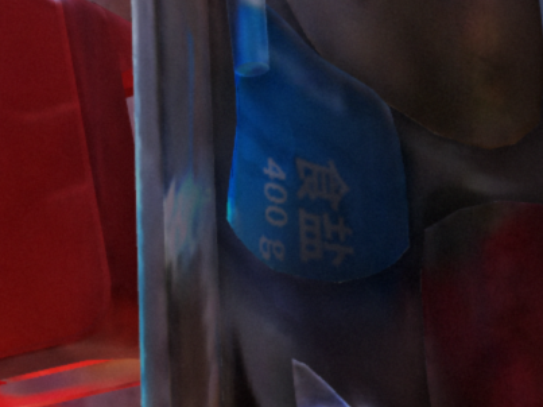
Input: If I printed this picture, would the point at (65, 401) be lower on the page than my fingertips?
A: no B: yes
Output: B
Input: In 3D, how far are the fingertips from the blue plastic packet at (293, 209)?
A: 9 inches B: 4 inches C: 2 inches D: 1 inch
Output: A
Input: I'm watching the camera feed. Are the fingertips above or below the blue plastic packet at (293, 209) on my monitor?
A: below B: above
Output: A
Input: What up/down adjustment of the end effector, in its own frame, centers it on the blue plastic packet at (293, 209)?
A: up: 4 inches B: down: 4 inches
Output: B
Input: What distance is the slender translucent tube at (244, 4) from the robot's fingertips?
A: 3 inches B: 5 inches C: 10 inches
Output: C
